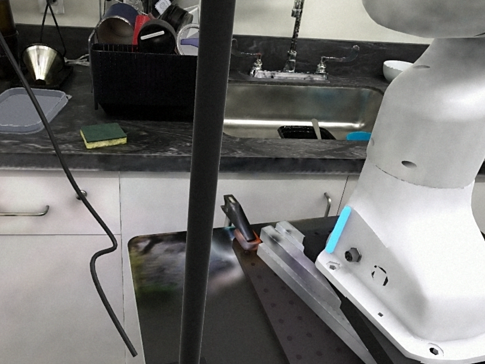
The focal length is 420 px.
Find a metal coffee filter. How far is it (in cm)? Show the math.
Location: (36, 60)
Endpoints: (28, 70), (59, 51)
Size in pixels = sqrt((59 - 28)**2 + (70 - 51)**2) = 36 px
Actual size ~ 9.3 cm
Depth = focal length * actual size / size in pixels = 420 * 9.3 / 36 = 108.5 cm
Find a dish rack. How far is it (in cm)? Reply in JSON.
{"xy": [166, 85], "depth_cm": 88.0}
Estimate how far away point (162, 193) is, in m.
0.869
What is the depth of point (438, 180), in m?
0.415
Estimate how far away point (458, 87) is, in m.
0.389
